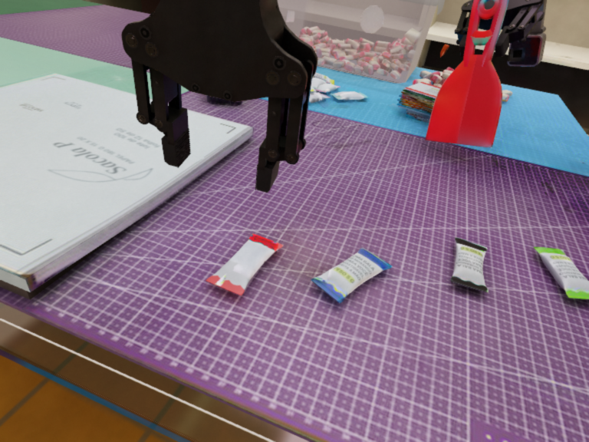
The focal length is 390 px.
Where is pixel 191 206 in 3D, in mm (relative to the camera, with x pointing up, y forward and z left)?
(13, 344, 91)

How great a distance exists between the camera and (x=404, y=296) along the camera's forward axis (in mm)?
281

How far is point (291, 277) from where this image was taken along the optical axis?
28.5cm

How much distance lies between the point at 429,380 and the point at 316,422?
0.073 meters

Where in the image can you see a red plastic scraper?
(451, 122)

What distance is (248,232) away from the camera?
322 mm

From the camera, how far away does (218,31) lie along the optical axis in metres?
0.170

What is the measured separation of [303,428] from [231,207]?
201 millimetres

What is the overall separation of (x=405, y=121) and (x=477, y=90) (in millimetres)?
145

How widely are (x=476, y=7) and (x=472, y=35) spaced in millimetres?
31

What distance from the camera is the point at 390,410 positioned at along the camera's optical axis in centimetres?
20.9

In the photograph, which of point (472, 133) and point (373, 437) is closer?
point (373, 437)

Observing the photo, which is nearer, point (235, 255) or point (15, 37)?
point (235, 255)

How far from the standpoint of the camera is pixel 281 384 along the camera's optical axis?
0.215 metres

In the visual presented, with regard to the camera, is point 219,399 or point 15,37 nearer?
point 219,399

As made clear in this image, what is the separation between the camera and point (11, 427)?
91.1 centimetres

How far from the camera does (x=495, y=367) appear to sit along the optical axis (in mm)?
239

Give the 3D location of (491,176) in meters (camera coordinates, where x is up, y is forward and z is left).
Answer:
(0.052, 0.463, -0.233)
